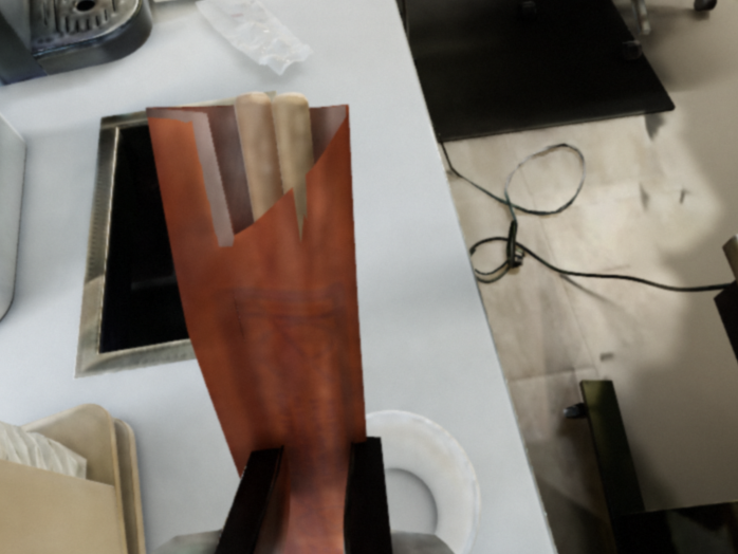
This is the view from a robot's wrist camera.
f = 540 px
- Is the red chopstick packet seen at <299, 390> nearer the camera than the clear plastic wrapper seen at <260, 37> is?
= Yes.
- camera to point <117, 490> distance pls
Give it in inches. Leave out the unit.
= 14.5
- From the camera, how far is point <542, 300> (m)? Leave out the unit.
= 1.384
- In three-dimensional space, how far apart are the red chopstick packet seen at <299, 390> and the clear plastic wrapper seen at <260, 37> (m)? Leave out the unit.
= 0.584
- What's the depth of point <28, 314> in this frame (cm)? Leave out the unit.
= 46.3
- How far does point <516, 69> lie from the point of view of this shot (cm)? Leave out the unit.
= 175.9
